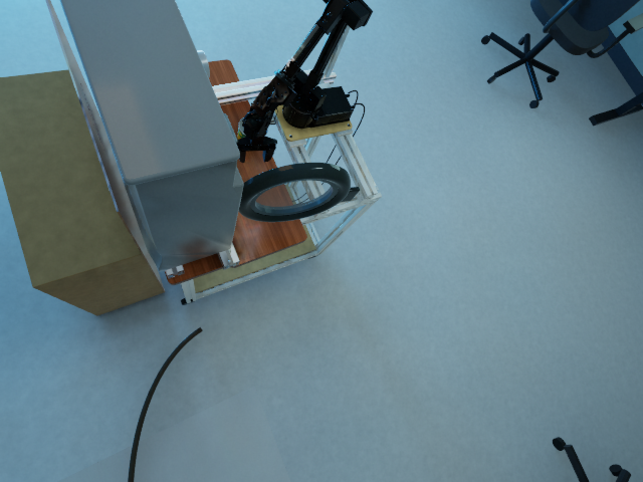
camera range gap point (42, 228) over the grey washing machine door at (292, 198) (m) = 0.153
point (263, 212) or point (104, 208) farther away = point (104, 208)
point (184, 185)-point (337, 209) closer to camera = point (184, 185)
point (295, 152) depth (from camera) (m) = 1.023
depth to point (272, 85) (m) = 0.736
